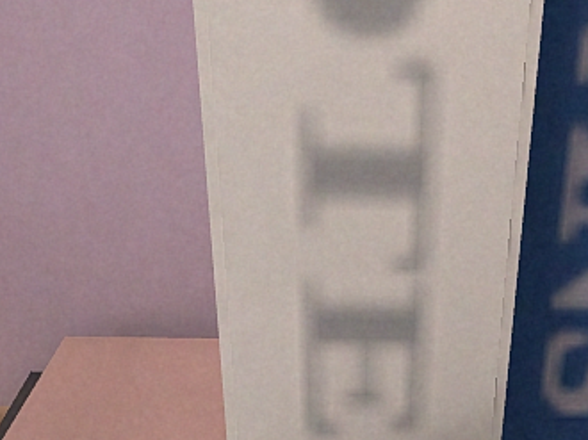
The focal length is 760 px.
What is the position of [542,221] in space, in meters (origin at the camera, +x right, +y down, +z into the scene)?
(0.034, 0.000, 0.100)

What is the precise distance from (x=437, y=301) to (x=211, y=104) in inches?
1.16

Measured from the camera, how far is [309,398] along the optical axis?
0.082m

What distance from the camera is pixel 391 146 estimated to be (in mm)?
73

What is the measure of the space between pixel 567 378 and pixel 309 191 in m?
0.056

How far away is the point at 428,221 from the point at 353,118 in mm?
12

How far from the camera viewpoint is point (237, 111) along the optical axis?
73 millimetres

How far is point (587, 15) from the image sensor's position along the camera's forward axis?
0.302 feet

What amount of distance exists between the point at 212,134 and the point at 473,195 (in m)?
0.026

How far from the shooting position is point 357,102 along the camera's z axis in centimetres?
7.2

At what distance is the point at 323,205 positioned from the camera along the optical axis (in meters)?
0.075

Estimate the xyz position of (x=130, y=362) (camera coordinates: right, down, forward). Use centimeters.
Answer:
(-9.0, 8.1, 43.1)

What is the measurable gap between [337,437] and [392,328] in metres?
0.015

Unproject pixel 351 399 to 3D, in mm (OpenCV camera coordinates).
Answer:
(6, 20, 81)

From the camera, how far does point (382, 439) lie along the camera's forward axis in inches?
3.24

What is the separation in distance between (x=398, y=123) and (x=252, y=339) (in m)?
0.027

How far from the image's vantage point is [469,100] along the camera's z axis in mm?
70

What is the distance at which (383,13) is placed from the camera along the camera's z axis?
0.069 meters
